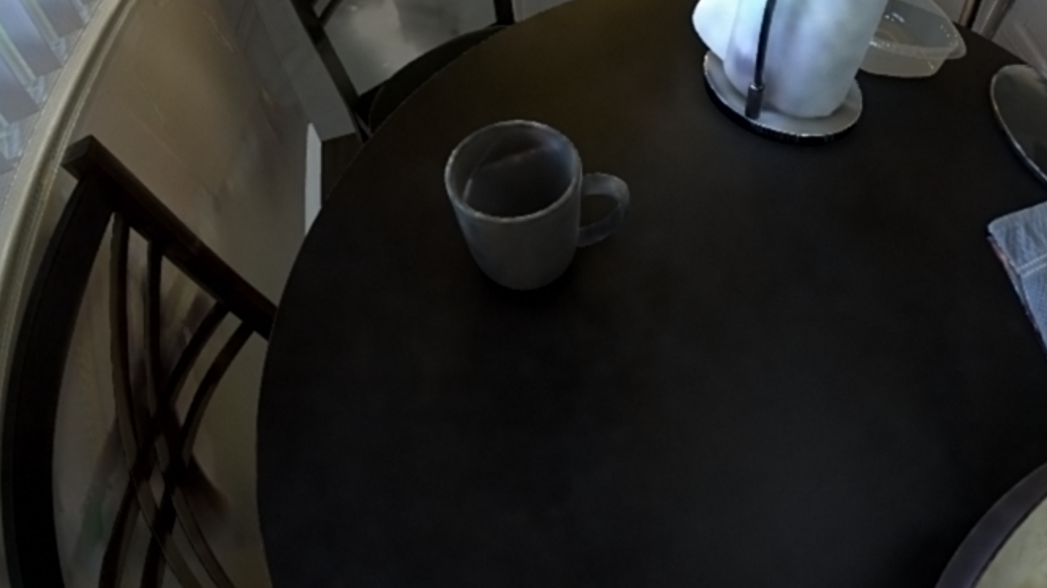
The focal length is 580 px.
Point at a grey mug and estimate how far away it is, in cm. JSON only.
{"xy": [514, 185], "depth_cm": 44.4}
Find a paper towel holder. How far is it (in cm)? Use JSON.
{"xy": [742, 109], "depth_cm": 52.7}
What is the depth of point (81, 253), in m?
0.360
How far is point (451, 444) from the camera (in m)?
0.378
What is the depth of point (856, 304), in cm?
43.2
